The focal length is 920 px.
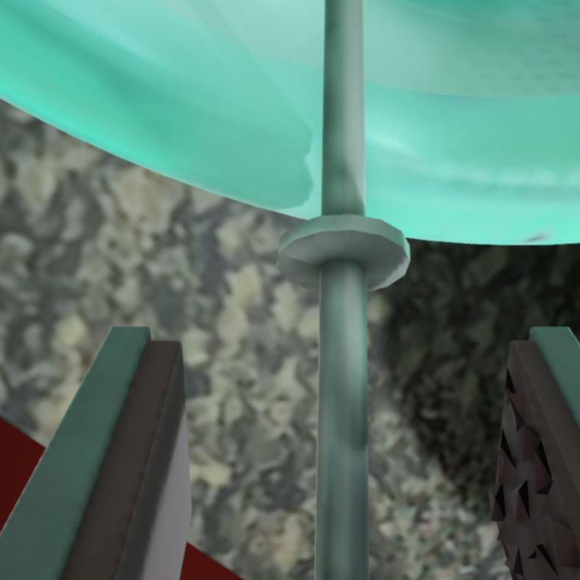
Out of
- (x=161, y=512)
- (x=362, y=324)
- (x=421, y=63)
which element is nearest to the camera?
(x=161, y=512)

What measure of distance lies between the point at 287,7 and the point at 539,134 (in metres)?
0.047

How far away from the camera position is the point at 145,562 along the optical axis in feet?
0.214

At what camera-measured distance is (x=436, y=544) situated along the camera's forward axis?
0.286m

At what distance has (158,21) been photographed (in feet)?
0.396

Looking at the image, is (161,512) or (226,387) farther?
(226,387)

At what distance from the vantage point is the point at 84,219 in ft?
0.723

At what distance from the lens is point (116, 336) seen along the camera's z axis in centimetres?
8.1

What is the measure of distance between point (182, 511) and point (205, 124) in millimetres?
48

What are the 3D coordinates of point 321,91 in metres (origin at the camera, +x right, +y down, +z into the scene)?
(0.004, -0.028, 0.129)

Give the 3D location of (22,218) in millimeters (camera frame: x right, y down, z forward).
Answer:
(-63, -17, 217)

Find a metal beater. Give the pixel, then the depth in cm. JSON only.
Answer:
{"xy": [318, 250], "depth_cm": 9.8}

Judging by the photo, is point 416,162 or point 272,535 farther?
point 272,535

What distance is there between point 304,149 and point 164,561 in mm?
58

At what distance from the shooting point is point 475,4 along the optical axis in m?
0.174

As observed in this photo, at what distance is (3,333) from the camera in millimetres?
228

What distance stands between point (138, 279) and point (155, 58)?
12.3 centimetres

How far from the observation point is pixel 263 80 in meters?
0.123
